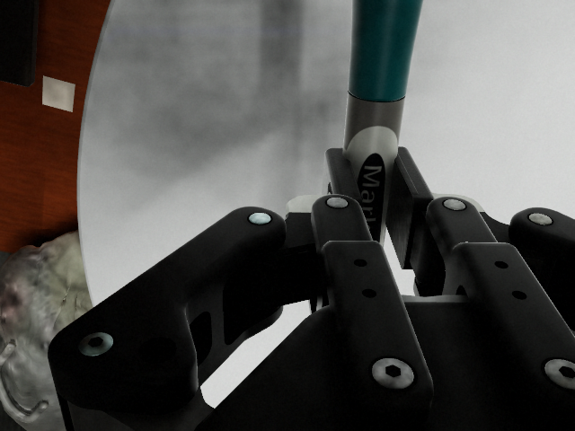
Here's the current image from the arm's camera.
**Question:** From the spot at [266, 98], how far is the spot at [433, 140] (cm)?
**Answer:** 7.8 cm

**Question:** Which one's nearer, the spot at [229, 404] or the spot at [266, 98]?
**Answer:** the spot at [229, 404]

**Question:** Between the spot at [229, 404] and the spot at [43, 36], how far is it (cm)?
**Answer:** 98.5 cm

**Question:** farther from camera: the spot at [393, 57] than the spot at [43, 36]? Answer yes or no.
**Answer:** no

